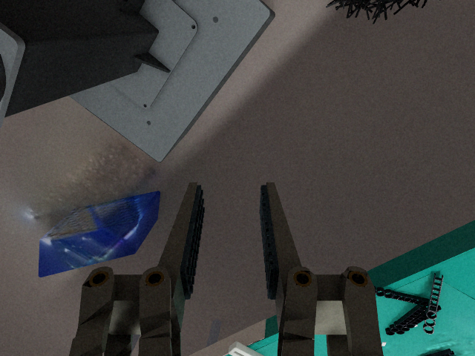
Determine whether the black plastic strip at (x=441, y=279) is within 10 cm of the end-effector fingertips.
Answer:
no
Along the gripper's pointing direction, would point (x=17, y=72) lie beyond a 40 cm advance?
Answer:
no
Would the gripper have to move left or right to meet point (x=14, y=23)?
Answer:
Confirmed: left.
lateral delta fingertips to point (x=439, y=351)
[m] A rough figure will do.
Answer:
It comes to 0.26 m right.
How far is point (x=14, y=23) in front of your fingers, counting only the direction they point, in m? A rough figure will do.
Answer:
0.25 m.
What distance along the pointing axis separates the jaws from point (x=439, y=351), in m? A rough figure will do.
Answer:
Roughly 0.04 m ahead of the tips.
